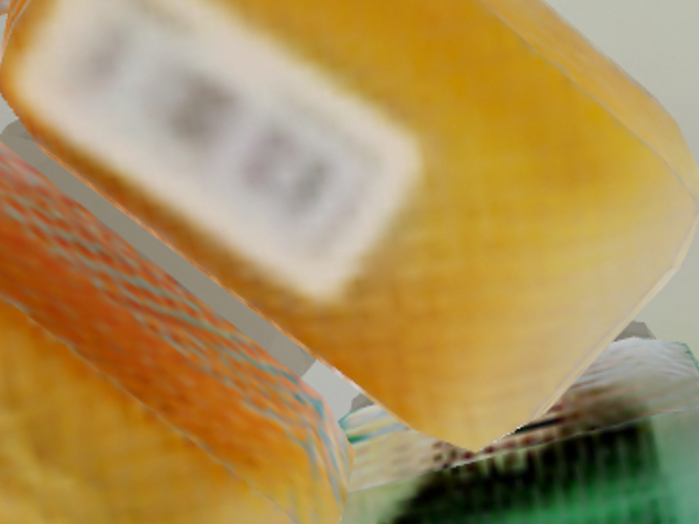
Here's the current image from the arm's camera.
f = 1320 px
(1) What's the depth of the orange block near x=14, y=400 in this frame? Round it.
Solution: 7 cm
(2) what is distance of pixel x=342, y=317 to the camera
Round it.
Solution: 7 cm
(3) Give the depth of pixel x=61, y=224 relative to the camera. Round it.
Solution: 8 cm
